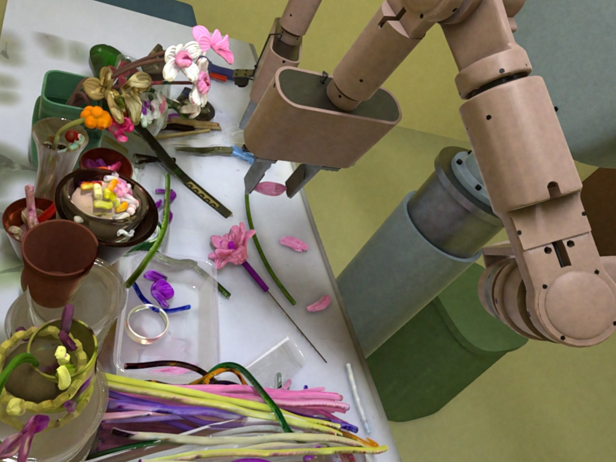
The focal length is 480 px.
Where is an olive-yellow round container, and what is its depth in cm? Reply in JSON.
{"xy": [39, 365], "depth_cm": 32.9}
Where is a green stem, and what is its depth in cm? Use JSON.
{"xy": [289, 298], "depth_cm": 75.2}
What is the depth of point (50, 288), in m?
0.39
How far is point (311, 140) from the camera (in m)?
0.52
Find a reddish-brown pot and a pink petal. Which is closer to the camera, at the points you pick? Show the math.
Reddish-brown pot: pixel (51, 260), depth ≈ 43.3 cm
Pink petal: pixel (262, 187), depth ≈ 64.4 cm
Comparison: 43.3 < 64.4
Closer to the camera: reddish-brown pot
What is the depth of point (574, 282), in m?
0.37
